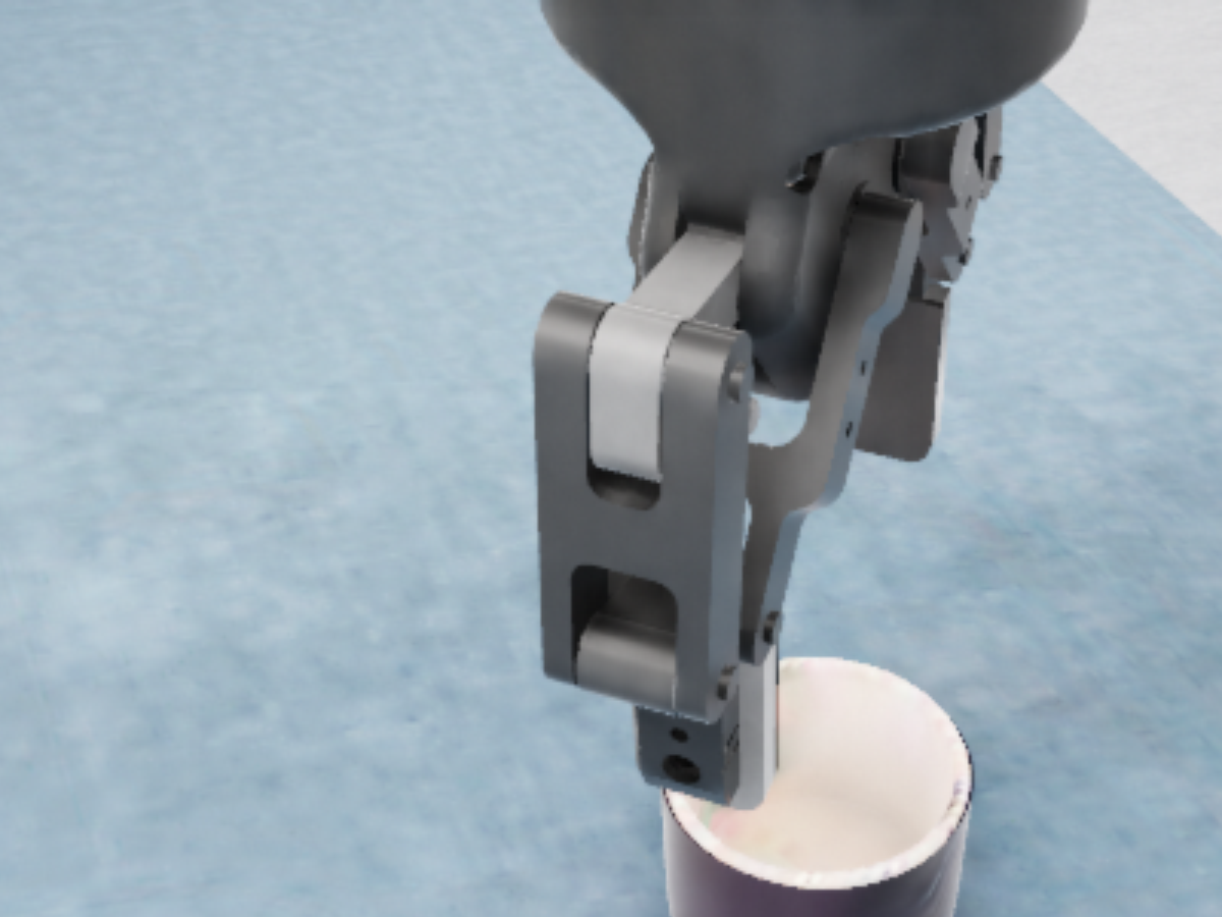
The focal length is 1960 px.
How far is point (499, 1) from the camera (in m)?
0.698
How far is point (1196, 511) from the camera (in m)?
0.494
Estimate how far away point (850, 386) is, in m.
0.273
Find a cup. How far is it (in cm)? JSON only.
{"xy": [804, 884], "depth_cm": 34.6}
